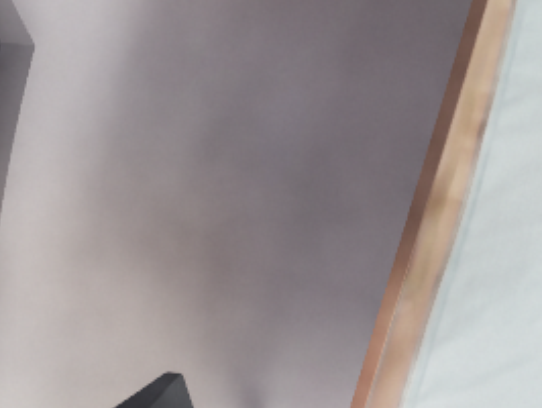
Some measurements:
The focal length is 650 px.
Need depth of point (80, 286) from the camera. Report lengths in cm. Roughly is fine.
84 centimetres.
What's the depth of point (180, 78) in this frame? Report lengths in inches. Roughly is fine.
32 inches.
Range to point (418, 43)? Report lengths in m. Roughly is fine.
0.86 metres.
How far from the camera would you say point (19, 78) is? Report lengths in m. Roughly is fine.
0.67 metres.
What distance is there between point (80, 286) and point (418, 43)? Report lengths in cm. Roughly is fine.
57 centimetres.
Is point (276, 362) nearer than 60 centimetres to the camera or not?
Nope.
